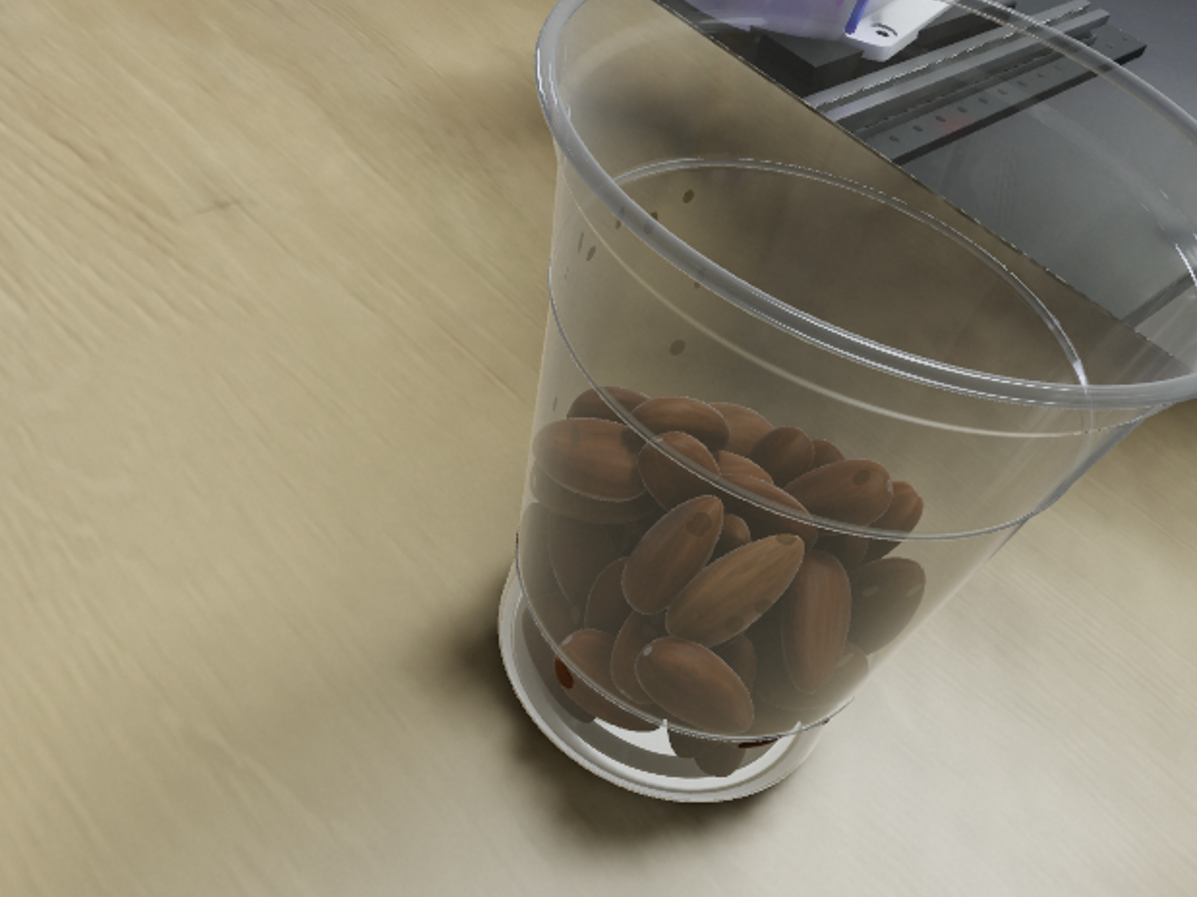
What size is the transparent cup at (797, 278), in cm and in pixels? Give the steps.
Actual span ≈ 11.3 cm
Opposite edges: (520, 520), (1074, 39)
Span in the image = √((1074 − 520)² + (520 − 39)²) = 734 px
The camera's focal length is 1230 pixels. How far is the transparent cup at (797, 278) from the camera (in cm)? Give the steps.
Distance = focal length × actual span ÷ span in the image = 1230 × 11.3 ÷ 734 = 18.9 cm
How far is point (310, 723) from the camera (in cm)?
21.7
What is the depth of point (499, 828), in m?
0.210
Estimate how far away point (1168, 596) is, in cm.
28.1
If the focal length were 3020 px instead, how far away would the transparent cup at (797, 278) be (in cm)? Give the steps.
Distance = focal length × actual span ÷ span in the image = 3020 × 11.3 ÷ 734 = 46.5 cm
